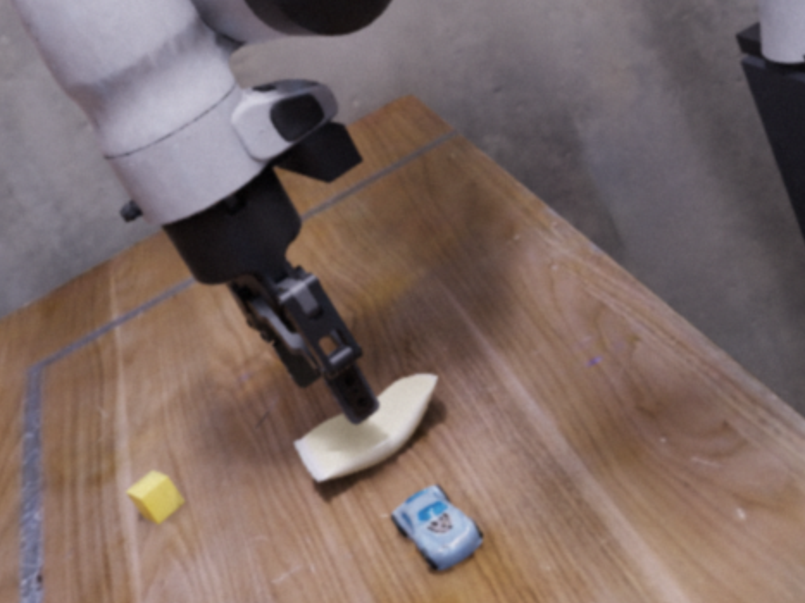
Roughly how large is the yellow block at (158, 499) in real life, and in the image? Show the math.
True size: about 3.3 cm
Edge pixels: (141, 478), (170, 514)
Size in the image = sqrt((170 - 141)^2 + (514 - 478)^2) = 46 px
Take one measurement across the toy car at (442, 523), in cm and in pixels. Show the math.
True size: about 3.1 cm
Edge pixels: (417, 546), (458, 509)
Size in the image = sqrt((458 - 417)^2 + (546 - 509)^2) = 55 px
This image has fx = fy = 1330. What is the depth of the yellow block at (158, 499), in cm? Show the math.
Depth = focal length * true size / size in the image = 1330 * 3.3 / 46 = 95.4 cm
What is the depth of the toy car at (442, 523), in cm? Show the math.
Depth = focal length * true size / size in the image = 1330 * 3.1 / 55 = 75.0 cm
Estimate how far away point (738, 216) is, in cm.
170.3
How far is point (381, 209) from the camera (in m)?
1.25
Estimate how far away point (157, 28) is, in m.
0.71
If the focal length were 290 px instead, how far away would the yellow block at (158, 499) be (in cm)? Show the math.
Depth = focal length * true size / size in the image = 290 * 3.3 / 46 = 20.8 cm
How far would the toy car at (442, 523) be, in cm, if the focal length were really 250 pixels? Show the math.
Depth = focal length * true size / size in the image = 250 * 3.1 / 55 = 14.1 cm
